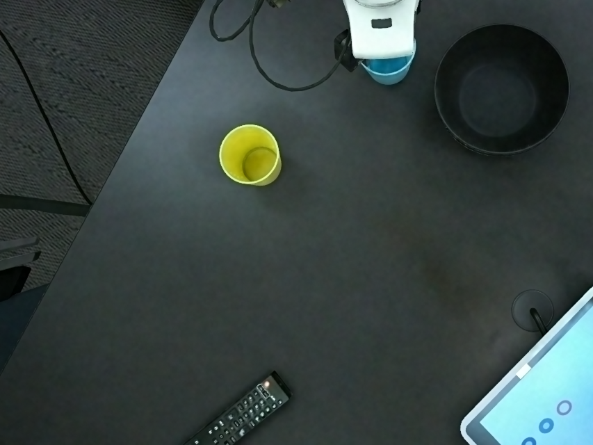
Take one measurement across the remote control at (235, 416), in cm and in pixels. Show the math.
Physical span ≈ 4.2 cm
Edges: (228, 407), (248, 432)
Apparent span = √((248 - 228)² + (432 - 407)²) = 32 px
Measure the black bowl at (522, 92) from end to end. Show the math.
Physical span ≈ 17.3 cm
Edges: (433, 88), (570, 88)
Apparent span = 570 - 433 = 137 px
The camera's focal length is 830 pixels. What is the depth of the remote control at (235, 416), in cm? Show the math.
Distance from the camera = focal length × physical span / apparent span = 830 × 4.2 / 32 = 108.9 cm
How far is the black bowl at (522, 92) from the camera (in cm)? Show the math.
Distance from the camera = focal length × physical span / apparent span = 830 × 17.3 / 137 = 104.8 cm
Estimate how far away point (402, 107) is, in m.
1.136
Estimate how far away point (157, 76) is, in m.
1.942
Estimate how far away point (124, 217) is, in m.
1.151
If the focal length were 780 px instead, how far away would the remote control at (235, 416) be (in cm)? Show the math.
Distance from the camera = focal length × physical span / apparent span = 780 × 4.2 / 32 = 102.4 cm
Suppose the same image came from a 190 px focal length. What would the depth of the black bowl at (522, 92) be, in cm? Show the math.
Distance from the camera = focal length × physical span / apparent span = 190 × 17.3 / 137 = 24.0 cm
